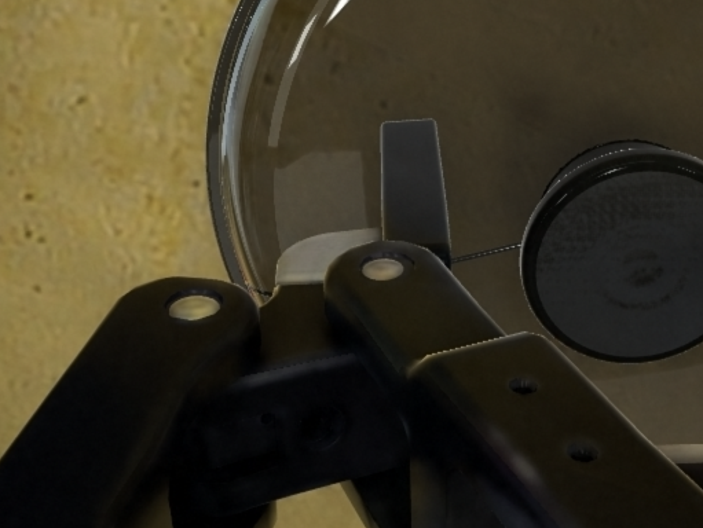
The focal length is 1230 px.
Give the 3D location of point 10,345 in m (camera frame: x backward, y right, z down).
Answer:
(-0.212, -0.058, 0.014)

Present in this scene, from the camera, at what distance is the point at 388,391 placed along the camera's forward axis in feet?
0.359

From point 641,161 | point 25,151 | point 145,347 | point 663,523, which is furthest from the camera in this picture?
point 25,151

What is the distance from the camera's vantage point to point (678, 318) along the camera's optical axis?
6.56 inches

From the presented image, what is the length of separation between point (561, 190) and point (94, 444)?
8.0 cm

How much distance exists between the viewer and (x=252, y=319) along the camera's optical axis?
116mm

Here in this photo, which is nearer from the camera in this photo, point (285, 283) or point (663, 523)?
point (663, 523)

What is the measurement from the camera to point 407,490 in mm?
126

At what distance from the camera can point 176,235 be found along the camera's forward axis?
20.1cm

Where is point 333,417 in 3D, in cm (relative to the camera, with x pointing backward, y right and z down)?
(-12.5, -0.2, 1.6)

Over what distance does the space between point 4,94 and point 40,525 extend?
0.373ft

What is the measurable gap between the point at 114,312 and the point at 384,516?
0.033 meters

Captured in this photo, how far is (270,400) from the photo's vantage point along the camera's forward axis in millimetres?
118

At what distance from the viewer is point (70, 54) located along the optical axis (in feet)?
0.614

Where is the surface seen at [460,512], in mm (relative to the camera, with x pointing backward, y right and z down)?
(-103, 9, 21)

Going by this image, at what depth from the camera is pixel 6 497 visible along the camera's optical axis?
3.69 inches

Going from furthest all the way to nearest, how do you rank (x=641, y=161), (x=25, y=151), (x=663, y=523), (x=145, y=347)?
(x=25, y=151), (x=641, y=161), (x=145, y=347), (x=663, y=523)

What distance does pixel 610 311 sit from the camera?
0.166m

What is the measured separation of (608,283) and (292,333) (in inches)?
2.33

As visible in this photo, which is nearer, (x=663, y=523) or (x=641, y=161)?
(x=663, y=523)

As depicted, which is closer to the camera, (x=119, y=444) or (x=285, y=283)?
(x=119, y=444)

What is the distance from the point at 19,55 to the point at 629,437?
12.8cm
